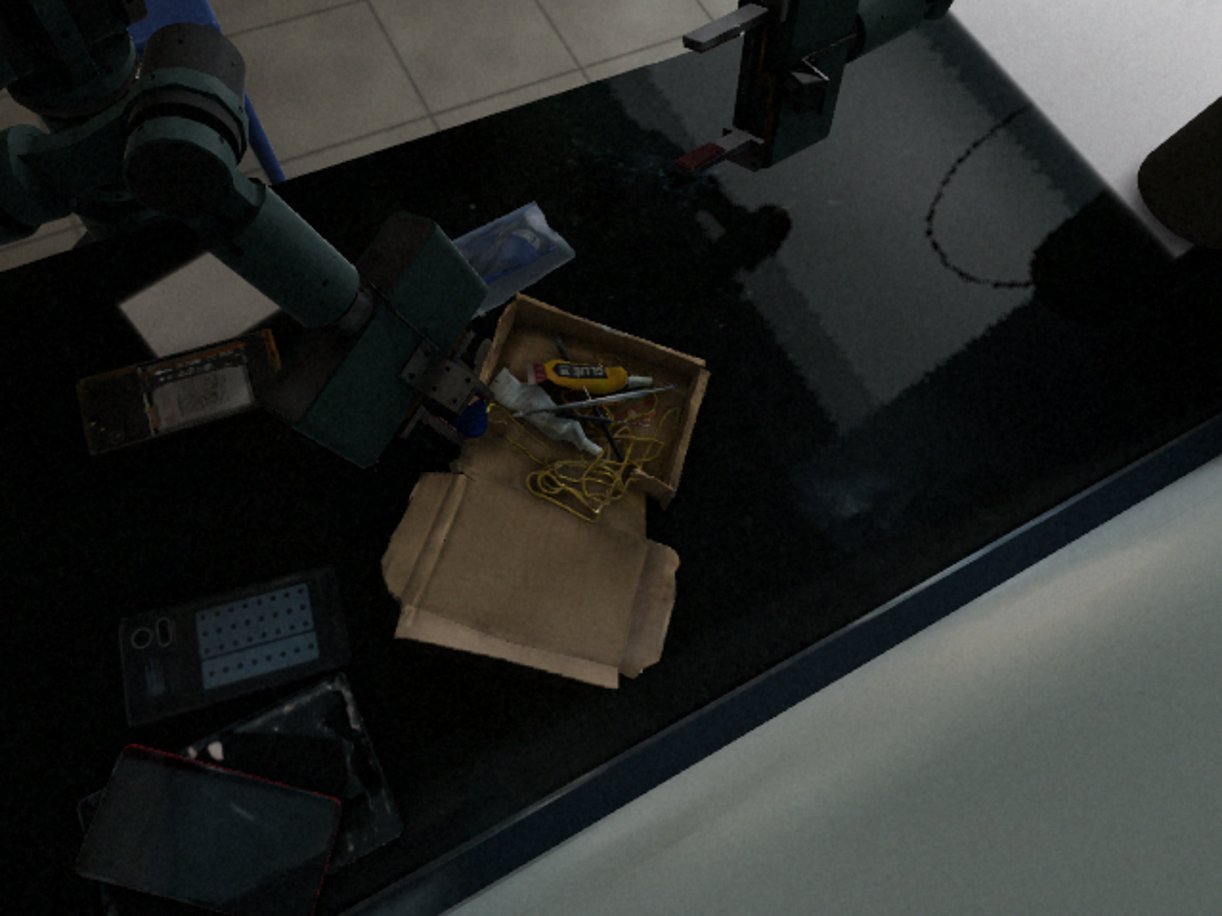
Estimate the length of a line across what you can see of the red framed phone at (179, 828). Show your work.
Physical size: about 15.5 cm
Edges: (97, 807), (326, 868)
Apparent size = sqrt((326 - 97)^2 + (868 - 807)^2) = 237 px
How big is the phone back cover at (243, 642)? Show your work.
Physical size: about 15.9 cm
Edges: (122, 675), (343, 616)
Apparent size = sqrt((343 - 122)^2 + (675 - 616)^2) = 229 px
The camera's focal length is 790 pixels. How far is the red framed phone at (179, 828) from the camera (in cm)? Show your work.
Depth = focal length * physical size / apparent size = 790 * 15.5 / 237 = 51.7 cm
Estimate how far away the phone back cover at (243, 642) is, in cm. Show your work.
Depth = focal length * physical size / apparent size = 790 * 15.9 / 229 = 54.9 cm
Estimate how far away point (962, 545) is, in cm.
66.1
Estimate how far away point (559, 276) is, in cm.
73.6
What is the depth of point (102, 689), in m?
0.563
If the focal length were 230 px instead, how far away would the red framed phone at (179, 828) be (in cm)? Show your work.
Depth = focal length * physical size / apparent size = 230 * 15.5 / 237 = 15.0 cm
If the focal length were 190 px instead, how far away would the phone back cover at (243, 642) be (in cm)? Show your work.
Depth = focal length * physical size / apparent size = 190 * 15.9 / 229 = 13.2 cm
